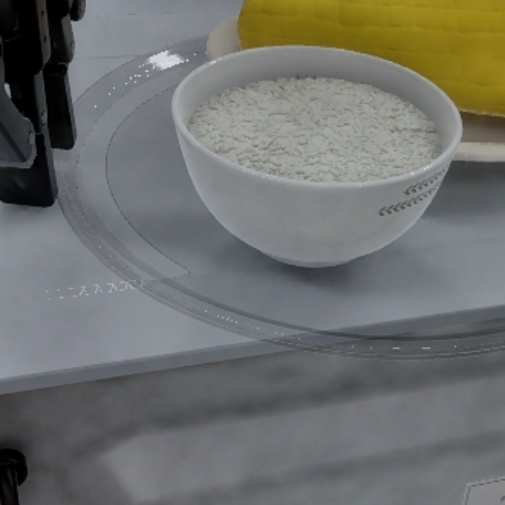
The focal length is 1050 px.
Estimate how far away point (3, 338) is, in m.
0.34
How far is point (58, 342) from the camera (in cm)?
34.6
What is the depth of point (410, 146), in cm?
36.8
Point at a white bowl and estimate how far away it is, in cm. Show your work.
Position in the image: (320, 216)
Edge pixels: (184, 156), (452, 156)
Size in pixels = 452 − 184 = 268 px
Physical size ≈ 8.8 cm
Depth = focal length × physical size ÷ size in pixels = 1050 × 8.8 ÷ 268 = 34.5 cm
